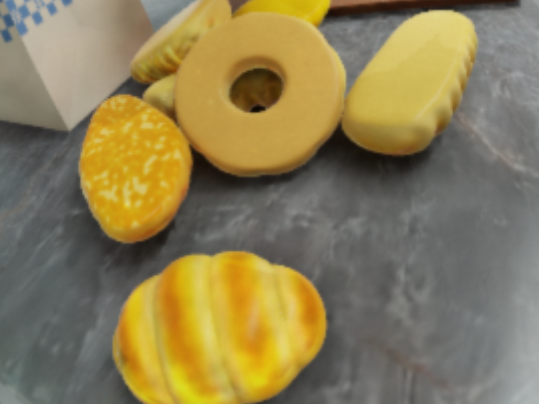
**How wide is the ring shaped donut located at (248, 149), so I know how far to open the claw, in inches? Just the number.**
3.9

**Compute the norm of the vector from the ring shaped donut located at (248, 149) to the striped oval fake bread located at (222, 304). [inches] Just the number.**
4.2

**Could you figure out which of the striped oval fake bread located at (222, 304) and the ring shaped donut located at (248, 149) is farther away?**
ring shaped donut

